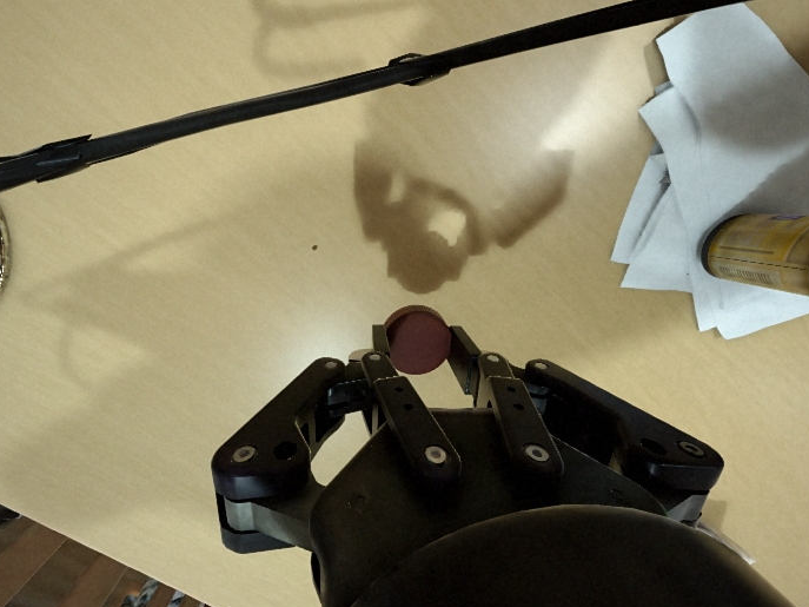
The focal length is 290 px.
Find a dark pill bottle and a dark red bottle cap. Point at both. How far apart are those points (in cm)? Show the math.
Dark pill bottle: pixel (750, 255), depth ≈ 17.9 cm
Dark red bottle cap: pixel (413, 325), depth ≈ 16.2 cm
Gap across the image ≈ 21.3 cm
Depth gap = 17.9 − 16.2 = 1.7 cm
Total distance = √(gap across the image² + depth gap²) = √(21.3² + 1.7²) = 21.4 cm
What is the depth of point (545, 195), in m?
0.20
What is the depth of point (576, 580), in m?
0.03
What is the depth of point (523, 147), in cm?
19.7
